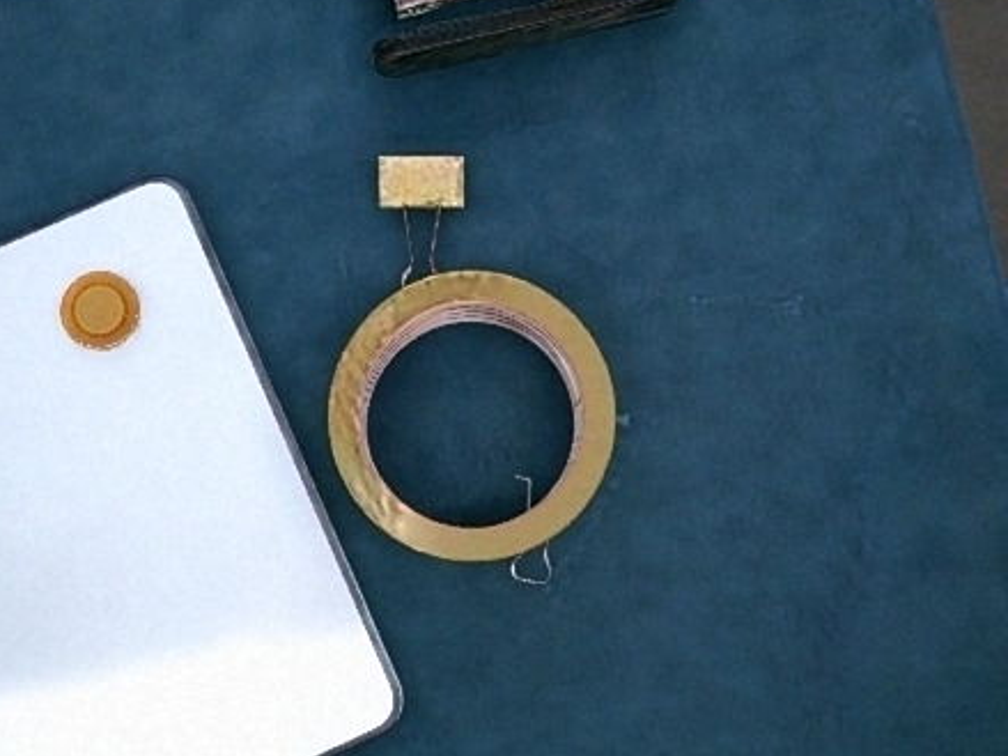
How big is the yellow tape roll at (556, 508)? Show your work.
Actual span ~ 9.9 cm
Opposite edges: (471, 271), (471, 560)
Span in the image = 560 - 271 = 289 px
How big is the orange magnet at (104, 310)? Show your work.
Actual span ~ 3.0 cm
Opposite edges: (60, 310), (139, 310)
Span in the image = 139 - 60 = 79 px
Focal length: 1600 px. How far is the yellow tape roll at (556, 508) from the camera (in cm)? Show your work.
Distance from the camera = focal length * actual span / span in the image = 1600 * 9.9 / 289 = 54.8 cm
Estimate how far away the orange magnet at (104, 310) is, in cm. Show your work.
Distance from the camera = focal length * actual span / span in the image = 1600 * 3.0 / 79 = 60.8 cm
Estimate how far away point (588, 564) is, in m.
0.591
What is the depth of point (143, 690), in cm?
57.9
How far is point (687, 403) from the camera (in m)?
0.600
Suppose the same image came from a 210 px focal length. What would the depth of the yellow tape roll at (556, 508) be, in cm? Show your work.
Distance from the camera = focal length * actual span / span in the image = 210 * 9.9 / 289 = 7.2 cm
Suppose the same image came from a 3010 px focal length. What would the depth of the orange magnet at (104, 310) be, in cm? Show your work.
Distance from the camera = focal length * actual span / span in the image = 3010 * 3.0 / 79 = 114.3 cm
